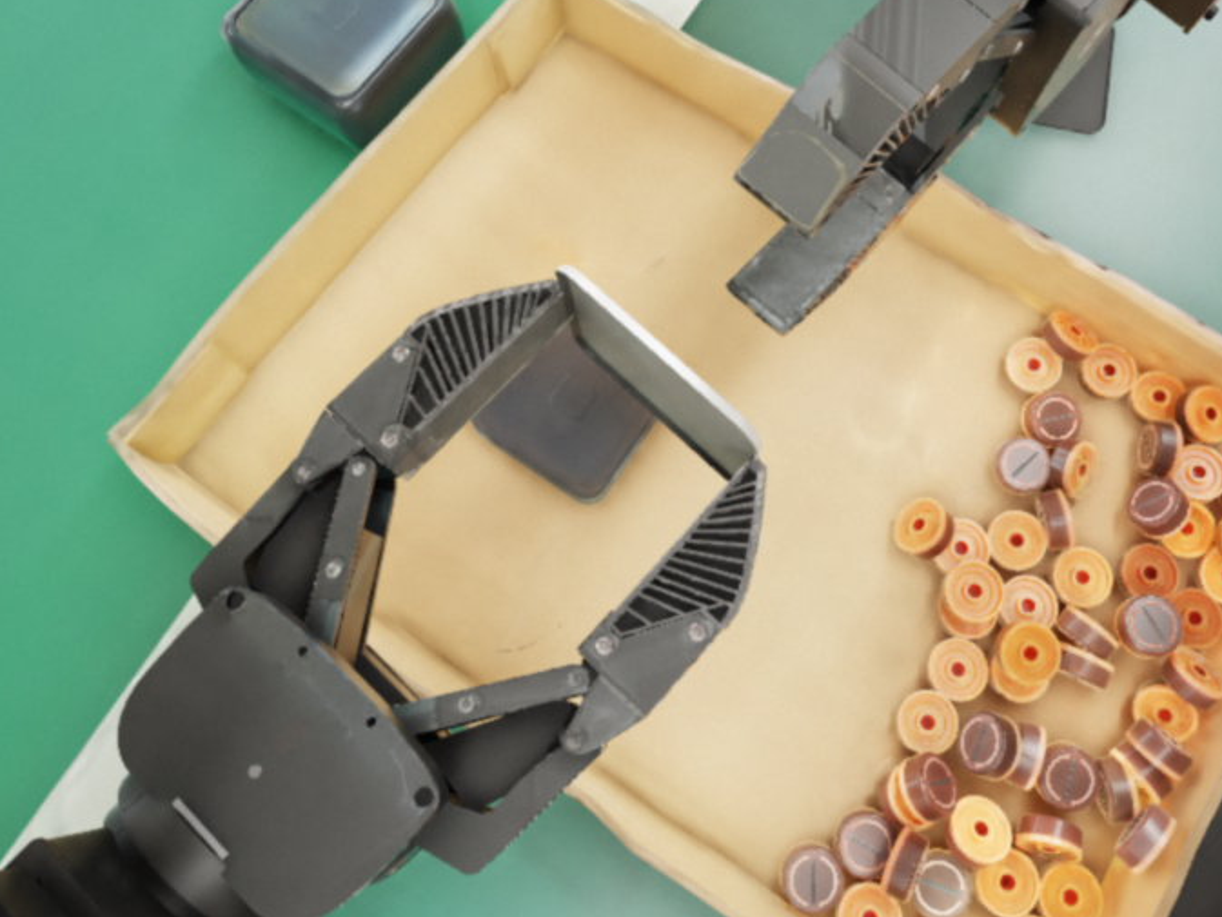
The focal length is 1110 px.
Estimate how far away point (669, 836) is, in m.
0.459
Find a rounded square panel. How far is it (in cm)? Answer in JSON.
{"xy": [719, 445], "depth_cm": 33.3}
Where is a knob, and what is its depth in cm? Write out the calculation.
Pixel: (983, 838)
Endpoints: (939, 849), (1037, 898)
Apparent size = sqrt((1037 - 939)^2 + (898 - 849)^2) = 110 px
Physical size ≈ 4.3 cm
Distance from the camera = focal length * physical size / apparent size = 1110 * 4.3 / 110 = 43.4 cm
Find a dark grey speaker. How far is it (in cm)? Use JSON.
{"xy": [315, 26], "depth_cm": 54.5}
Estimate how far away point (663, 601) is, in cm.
29.3
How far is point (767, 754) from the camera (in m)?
0.483
